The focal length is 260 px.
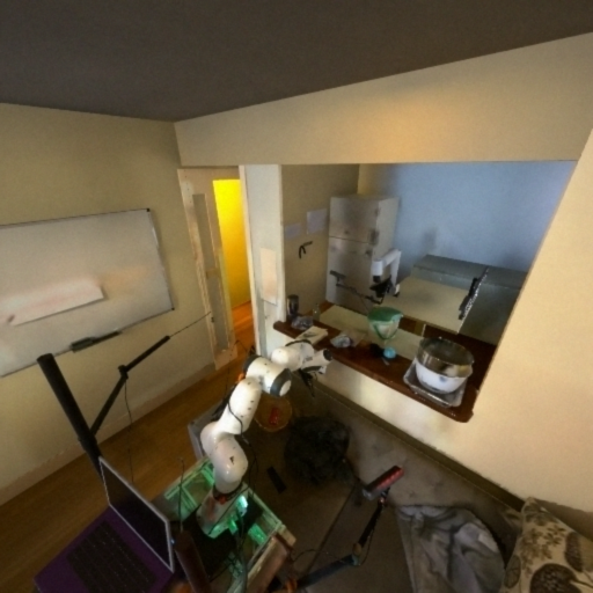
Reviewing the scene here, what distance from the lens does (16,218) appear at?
151.8 centimetres

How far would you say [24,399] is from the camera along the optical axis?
1785 mm

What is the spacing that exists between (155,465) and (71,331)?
4.022 feet

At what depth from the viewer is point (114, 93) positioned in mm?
1203

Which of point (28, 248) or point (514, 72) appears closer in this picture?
point (514, 72)

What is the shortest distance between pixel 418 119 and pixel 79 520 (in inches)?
119.35

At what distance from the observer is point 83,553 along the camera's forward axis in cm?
83.9

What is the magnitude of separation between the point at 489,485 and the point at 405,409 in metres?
0.481

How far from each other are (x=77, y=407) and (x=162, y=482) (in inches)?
62.45

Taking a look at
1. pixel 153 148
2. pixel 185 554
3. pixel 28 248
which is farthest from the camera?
pixel 153 148

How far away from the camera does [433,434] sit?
1.441 m

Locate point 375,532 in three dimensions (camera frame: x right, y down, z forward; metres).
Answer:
(0.408, 1.212, 1.332)

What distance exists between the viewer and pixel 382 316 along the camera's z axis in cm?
187.9

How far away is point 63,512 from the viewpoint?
1.802 meters

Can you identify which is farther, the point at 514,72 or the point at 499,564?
the point at 499,564

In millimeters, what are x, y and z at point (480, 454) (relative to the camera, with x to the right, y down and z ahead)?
(922, 794, 1301)

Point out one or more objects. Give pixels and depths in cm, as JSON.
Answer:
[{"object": "steel mixing bowl", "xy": [427, 356], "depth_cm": 126.6}, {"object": "dark grey blanket", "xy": [313, 446], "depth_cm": 159.8}, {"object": "grey cloth", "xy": [433, 550], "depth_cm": 120.5}]

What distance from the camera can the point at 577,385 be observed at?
0.955 m
